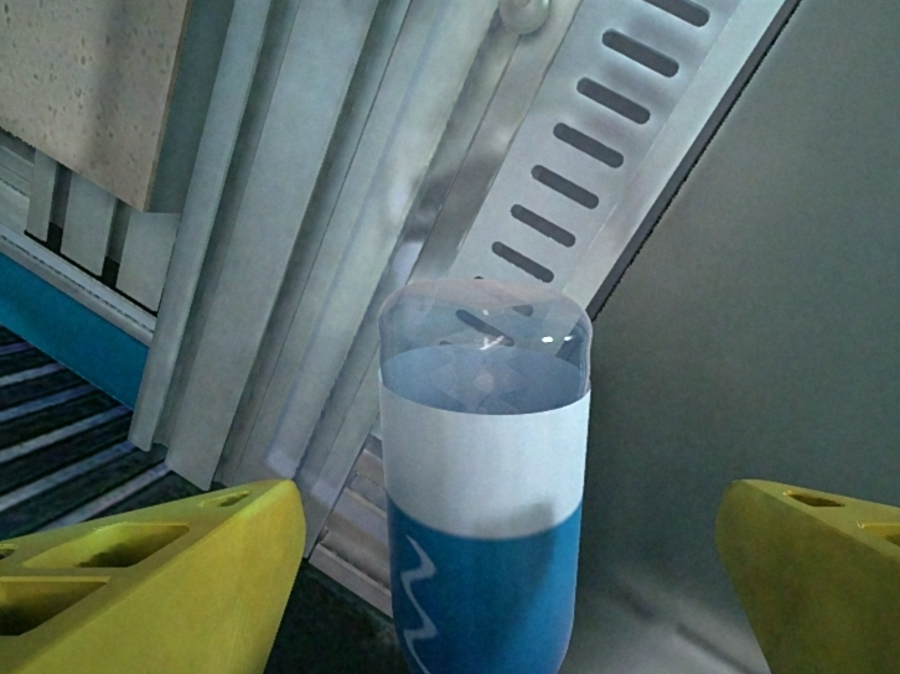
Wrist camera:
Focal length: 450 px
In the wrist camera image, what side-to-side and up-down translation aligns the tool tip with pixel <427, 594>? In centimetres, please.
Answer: Left 1.7 centimetres, down 3.0 centimetres
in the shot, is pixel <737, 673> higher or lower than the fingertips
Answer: Lower
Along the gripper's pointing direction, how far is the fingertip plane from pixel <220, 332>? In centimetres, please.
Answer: 8.6 centimetres
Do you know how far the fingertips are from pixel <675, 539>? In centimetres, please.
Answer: 7.7 centimetres
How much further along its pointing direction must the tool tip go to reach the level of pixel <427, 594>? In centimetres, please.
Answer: 0.6 centimetres
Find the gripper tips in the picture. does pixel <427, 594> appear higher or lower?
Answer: Lower
